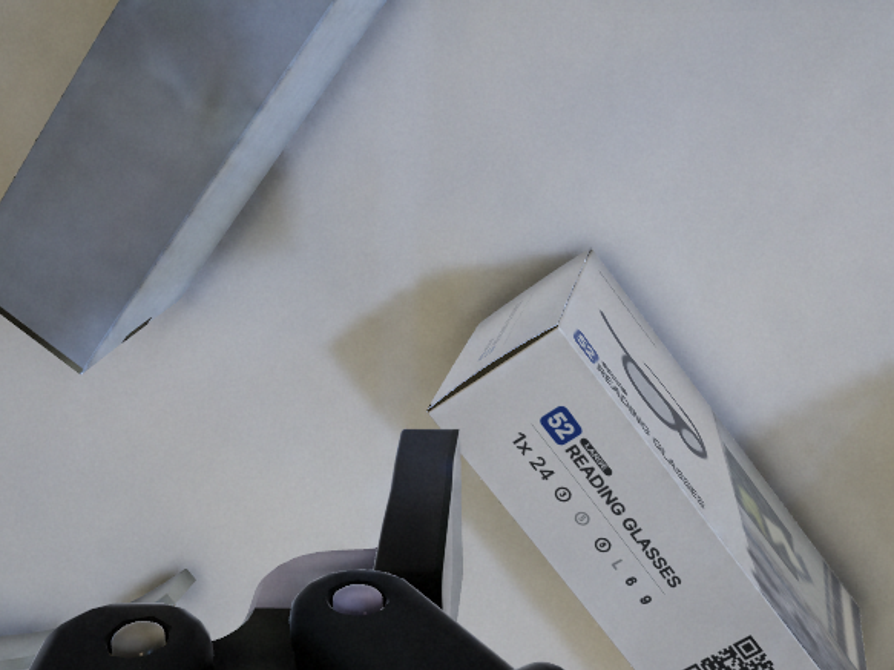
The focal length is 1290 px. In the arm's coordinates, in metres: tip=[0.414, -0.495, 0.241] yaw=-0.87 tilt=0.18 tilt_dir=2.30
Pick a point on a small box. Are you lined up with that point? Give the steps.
Small box: pixel (85, 287)
Spot straight below the gripper: (782, 93)
Gap right in the image ≈ -0.213 m
Gap up in the image ≈ -0.059 m
Image right, in the arm's axes = (cos(yaw), sin(yaw)) = (cos(-0.87), sin(-0.87)) = (0.645, -0.764)
Image up, in the arm's axes = (-sin(yaw), cos(yaw)) = (0.764, 0.645)
Move = gap right × image right + gap up × image up = -0.213 × (0.645, -0.764) + (-0.059) × (0.764, 0.645) = (-0.182, 0.125) m
Goal = tip + move = (0.414, -0.495) + (-0.182, 0.125) = (0.232, -0.370) m
Length of the move = √((-0.182)² + 0.125²) = 0.221 m
Lined up (within 0.02 m)? 0.221 ≥ 0.02, so no
